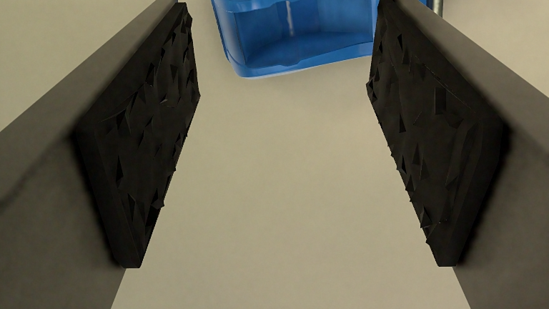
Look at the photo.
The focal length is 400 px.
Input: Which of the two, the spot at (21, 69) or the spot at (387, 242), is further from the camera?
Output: spot at (387, 242)
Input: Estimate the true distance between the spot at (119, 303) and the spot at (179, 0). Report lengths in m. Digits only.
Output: 0.264
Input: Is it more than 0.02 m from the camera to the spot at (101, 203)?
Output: Yes.
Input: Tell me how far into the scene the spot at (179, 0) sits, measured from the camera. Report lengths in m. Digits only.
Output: 0.203
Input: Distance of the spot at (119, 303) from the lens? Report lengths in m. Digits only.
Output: 0.346
